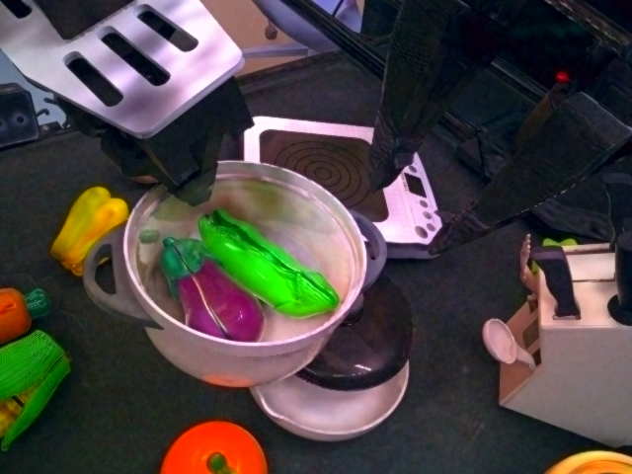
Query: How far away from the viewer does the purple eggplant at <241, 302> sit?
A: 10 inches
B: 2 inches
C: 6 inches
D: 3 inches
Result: A
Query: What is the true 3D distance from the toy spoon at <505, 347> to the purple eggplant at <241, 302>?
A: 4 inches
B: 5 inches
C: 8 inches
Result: C
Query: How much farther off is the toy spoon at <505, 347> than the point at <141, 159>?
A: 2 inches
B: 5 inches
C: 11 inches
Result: B
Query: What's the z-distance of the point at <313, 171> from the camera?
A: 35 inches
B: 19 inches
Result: B
